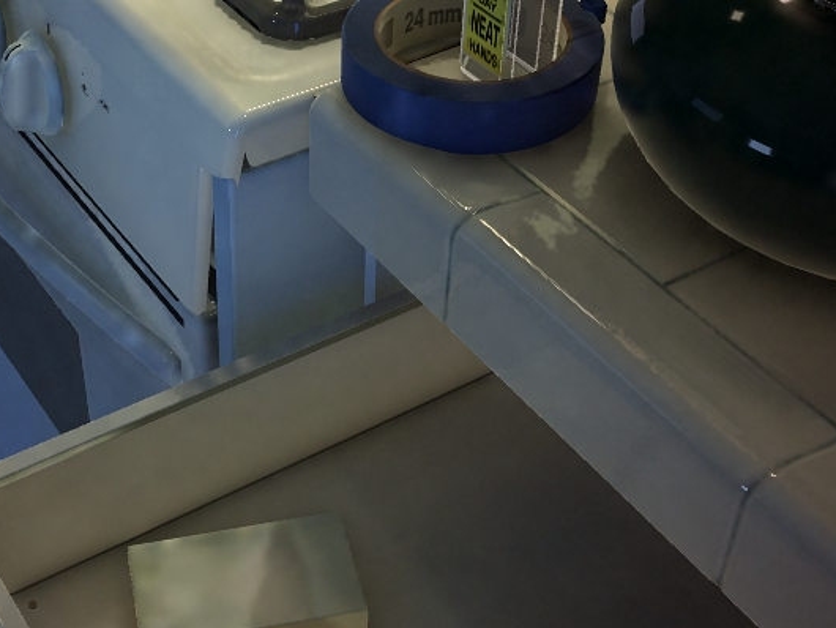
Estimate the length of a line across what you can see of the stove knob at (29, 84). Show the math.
Physical span ≈ 5.3 cm
Edges: (29, 30), (29, 130)
Span in pixels = 130 − 30 = 100 px
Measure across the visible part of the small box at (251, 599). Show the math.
Physical span ≈ 9.5 cm
Edges: (137, 619), (359, 582)
Span in pixels = √((359 − 137)² + (619 − 582)²) = 225 px
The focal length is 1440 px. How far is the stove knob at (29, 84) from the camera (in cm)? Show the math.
Distance = focal length × physical span / span in pixels = 1440 × 5.3 / 100 = 76.3 cm
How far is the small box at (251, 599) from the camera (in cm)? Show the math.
Distance = focal length × physical span / span in pixels = 1440 × 9.5 / 225 = 60.8 cm
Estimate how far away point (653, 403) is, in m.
0.482
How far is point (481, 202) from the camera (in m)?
0.558
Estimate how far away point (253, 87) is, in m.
0.626
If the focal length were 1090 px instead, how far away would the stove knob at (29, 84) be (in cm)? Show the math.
Distance = focal length × physical span / span in pixels = 1090 × 5.3 / 100 = 57.8 cm
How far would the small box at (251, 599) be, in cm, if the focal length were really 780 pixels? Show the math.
Distance = focal length × physical span / span in pixels = 780 × 9.5 / 225 = 32.9 cm
